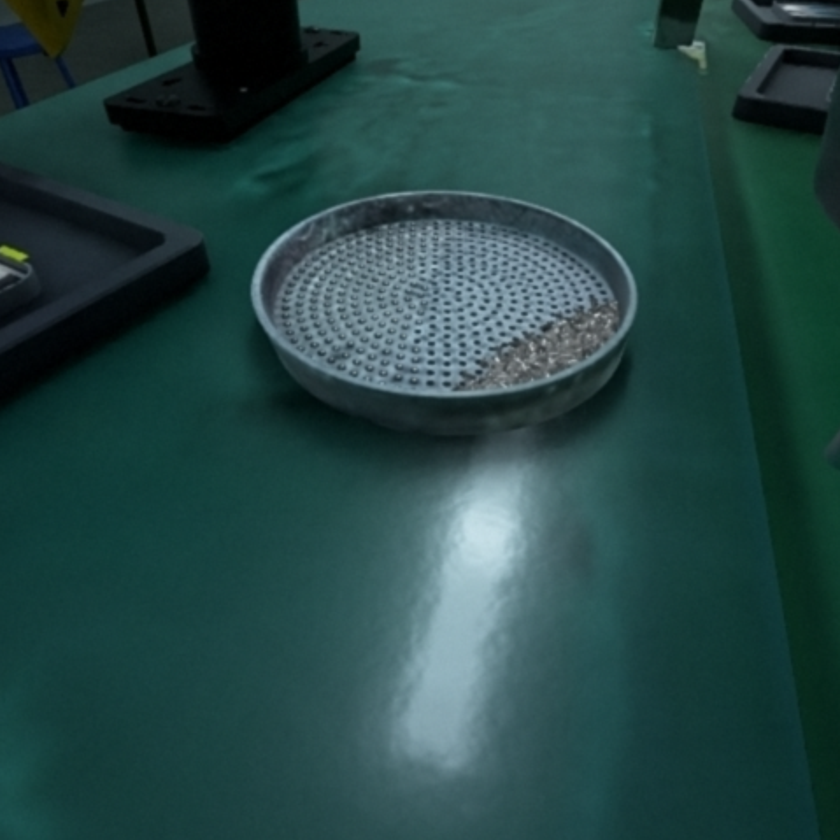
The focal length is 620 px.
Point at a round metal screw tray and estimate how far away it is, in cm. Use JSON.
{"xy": [493, 274], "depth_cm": 21.1}
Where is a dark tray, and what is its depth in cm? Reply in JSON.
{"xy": [104, 270], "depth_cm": 21.2}
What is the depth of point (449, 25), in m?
0.548
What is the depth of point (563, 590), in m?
0.128
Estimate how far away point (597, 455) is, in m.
0.157
